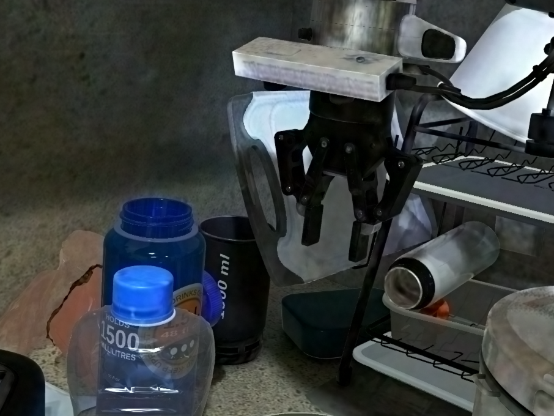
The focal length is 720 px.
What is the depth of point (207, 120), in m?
1.14
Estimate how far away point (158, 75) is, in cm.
104.5
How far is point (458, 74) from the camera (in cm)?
89.8
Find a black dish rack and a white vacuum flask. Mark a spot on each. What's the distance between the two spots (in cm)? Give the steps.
Black dish rack: at (462, 177), depth: about 97.1 cm
White vacuum flask: at (467, 258), depth: about 95.6 cm
Offset in the image plane: about 10.7 cm
Depth offset = 97.1 - 95.6 = 1.5 cm
Total distance = sqrt(offset in the image plane^2 + depth offset^2) = sqrt(10.7^2 + 1.5^2) = 10.8 cm
